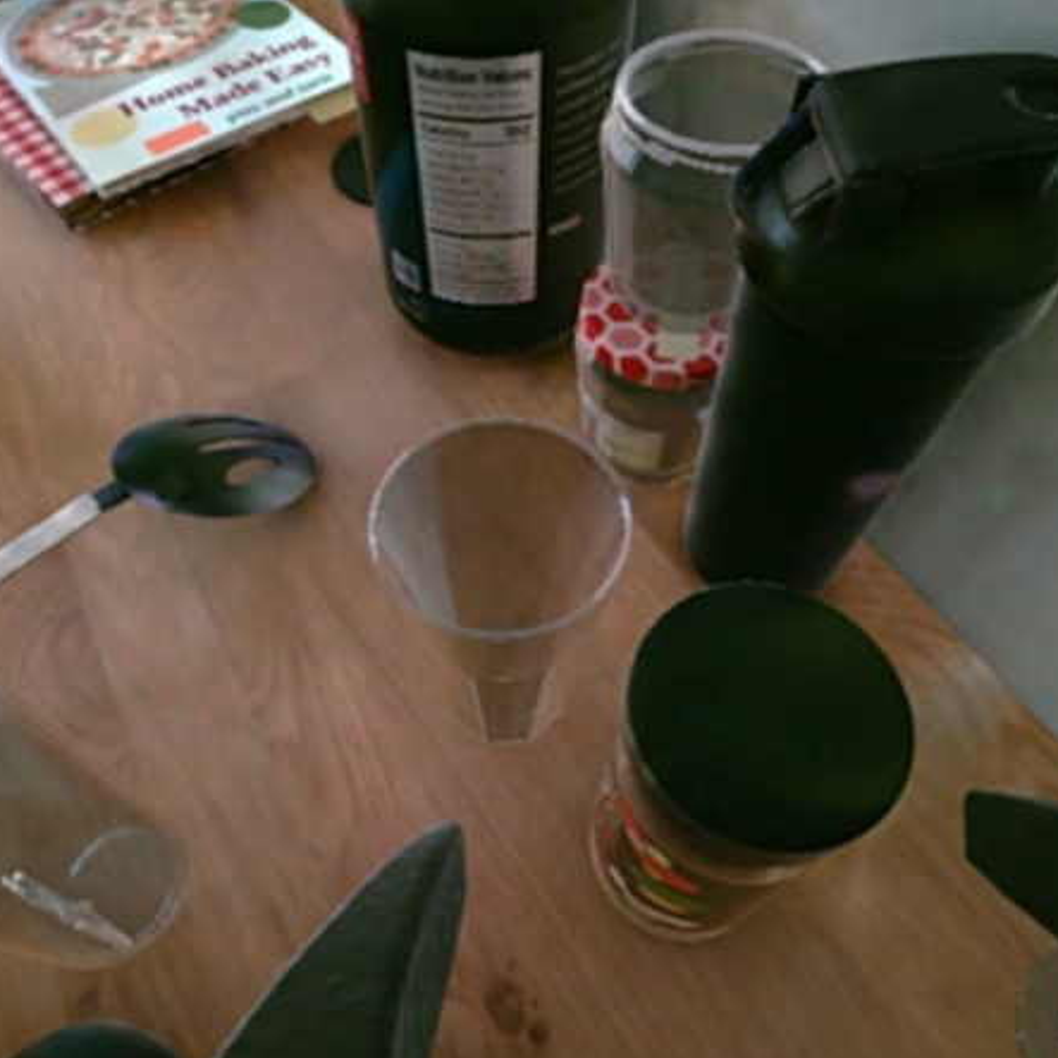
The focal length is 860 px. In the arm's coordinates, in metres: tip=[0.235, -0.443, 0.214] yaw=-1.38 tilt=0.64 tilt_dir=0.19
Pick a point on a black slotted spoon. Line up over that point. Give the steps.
Black slotted spoon: at (175, 464)
Spot straight below the gripper: (607, 981)
Gap right in the picture ≈ -0.174 m
Gap up in the picture ≈ 0.212 m
Picture right, in the arm's axes = (cos(yaw), sin(yaw)) = (cos(-1.38), sin(-1.38)) = (0.190, -0.982)
Picture up, in the arm's axes = (-sin(yaw), cos(yaw)) = (0.982, 0.190)
Move = gap right × picture right + gap up × picture up = -0.174 × (0.190, -0.982) + 0.212 × (0.982, 0.190) = (0.175, 0.211) m
New position = tip + move = (0.235, -0.443) + (0.175, 0.211) = (0.410, -0.232) m
Length of the move = √(0.175² + 0.211²) = 0.274 m
Lined up before moving (within 0.02 m)? 0.274 ≥ 0.02, so no
